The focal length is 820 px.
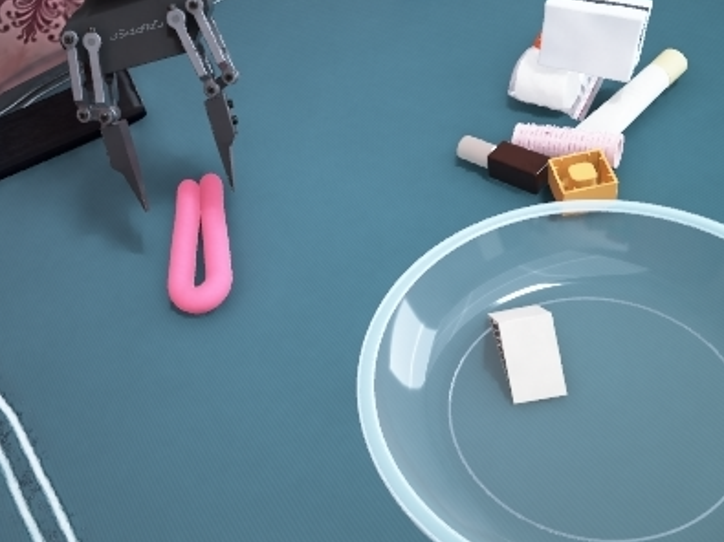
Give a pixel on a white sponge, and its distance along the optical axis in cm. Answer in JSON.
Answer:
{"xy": [591, 48], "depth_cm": 53.9}

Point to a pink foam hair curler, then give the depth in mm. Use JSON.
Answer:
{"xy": [184, 246], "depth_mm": 536}

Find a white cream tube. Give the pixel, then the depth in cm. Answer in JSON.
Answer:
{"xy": [631, 99], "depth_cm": 55.8}

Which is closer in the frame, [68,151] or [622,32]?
[622,32]

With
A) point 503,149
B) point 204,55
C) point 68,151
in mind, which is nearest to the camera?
point 204,55

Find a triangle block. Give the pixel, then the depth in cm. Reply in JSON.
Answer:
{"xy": [521, 346], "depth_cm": 43.4}

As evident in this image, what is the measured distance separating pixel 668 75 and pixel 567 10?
0.090 meters

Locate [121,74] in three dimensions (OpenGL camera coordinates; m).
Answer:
(-0.208, 0.172, -0.702)

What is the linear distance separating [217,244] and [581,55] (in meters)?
0.264

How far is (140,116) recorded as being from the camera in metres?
0.662

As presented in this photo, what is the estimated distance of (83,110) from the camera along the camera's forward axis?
0.492m

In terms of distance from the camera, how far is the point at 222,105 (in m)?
0.496

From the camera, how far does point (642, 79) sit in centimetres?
56.4

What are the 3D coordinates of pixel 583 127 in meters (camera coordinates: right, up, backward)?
(0.146, 0.095, -0.561)

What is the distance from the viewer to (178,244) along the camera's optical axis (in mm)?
538

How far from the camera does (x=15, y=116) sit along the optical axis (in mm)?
688

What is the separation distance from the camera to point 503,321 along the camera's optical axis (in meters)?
0.435

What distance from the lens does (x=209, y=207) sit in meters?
0.557

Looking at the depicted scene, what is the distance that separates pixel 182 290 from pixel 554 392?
23.0cm

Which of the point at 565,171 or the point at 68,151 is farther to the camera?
the point at 68,151

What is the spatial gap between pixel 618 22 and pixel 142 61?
29.0cm
